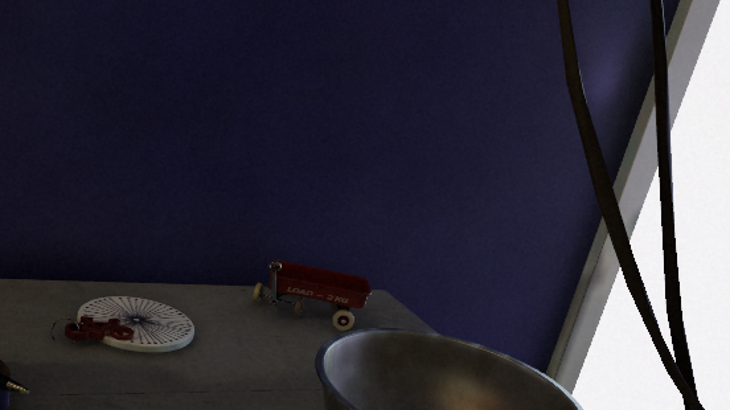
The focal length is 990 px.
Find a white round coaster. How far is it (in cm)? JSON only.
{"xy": [160, 320], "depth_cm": 88.2}
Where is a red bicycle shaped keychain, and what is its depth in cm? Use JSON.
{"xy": [99, 327], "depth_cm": 83.4}
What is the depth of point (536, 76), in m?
1.088
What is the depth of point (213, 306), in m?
0.959
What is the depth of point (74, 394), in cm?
74.6
